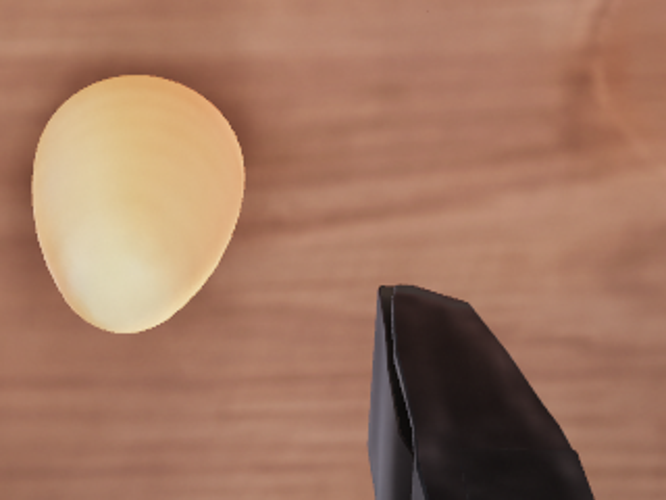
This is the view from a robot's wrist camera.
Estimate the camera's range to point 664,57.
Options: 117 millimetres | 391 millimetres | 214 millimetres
214 millimetres

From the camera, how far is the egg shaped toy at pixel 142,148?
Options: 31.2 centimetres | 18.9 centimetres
18.9 centimetres

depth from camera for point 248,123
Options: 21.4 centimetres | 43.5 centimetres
21.4 centimetres

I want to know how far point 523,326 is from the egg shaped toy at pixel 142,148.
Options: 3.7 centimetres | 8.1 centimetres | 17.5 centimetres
8.1 centimetres

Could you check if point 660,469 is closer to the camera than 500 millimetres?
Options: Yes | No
Yes

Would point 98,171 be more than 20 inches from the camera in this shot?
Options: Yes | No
No

